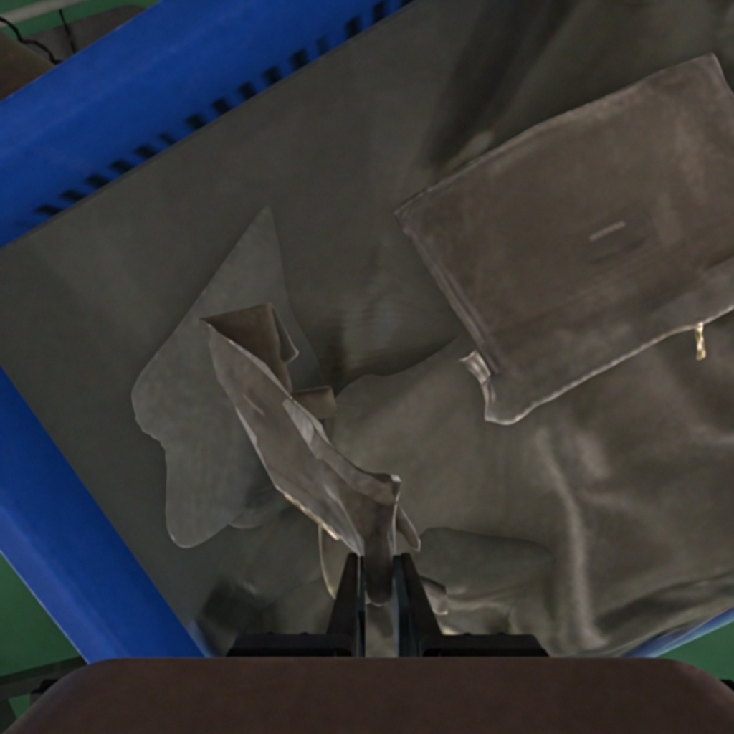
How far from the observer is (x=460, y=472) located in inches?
13.51

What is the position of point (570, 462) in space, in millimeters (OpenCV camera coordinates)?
(128, 60, 334)

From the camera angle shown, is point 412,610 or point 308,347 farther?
point 308,347

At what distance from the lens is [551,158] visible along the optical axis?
29.5 cm

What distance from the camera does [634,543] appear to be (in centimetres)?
33.2

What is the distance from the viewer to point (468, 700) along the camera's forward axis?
0.299 ft

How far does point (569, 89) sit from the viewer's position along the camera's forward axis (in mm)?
330

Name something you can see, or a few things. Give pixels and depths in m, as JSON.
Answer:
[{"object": "brown fabric panel", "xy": [256, 388], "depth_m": 0.241}]

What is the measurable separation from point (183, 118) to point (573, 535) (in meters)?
0.38

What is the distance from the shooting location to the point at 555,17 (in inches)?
12.76

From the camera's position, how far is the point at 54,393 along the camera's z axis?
1.211ft

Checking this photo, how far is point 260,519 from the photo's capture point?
1.210 feet

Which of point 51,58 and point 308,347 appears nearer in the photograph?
point 308,347

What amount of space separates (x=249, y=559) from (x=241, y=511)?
0.218 feet

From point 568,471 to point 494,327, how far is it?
10.6 cm

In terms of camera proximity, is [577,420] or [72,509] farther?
[72,509]

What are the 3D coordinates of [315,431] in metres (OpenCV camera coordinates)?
(-0.020, 0.025, 0.204)

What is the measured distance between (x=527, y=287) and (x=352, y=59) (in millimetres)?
179
